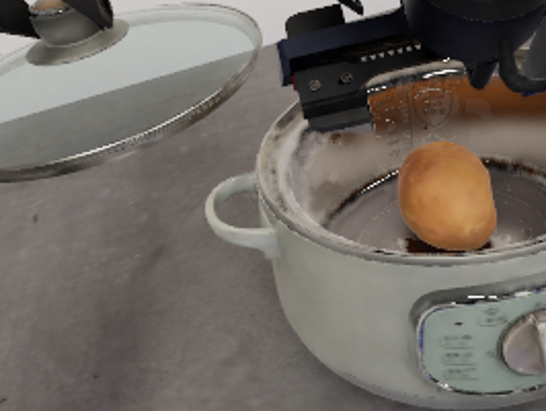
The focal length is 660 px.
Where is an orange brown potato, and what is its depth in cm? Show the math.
Position in the image: (425, 200)
Endpoints: (398, 196), (492, 196)
Apparent size = 492 − 398 = 94 px
Physical size ≈ 6.0 cm
Depth = focal length × physical size / apparent size = 660 × 6.0 / 94 = 42.1 cm
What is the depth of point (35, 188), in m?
0.736
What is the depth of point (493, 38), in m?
0.247
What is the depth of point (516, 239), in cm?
43.8
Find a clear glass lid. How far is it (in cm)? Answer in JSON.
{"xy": [154, 85], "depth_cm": 37.6}
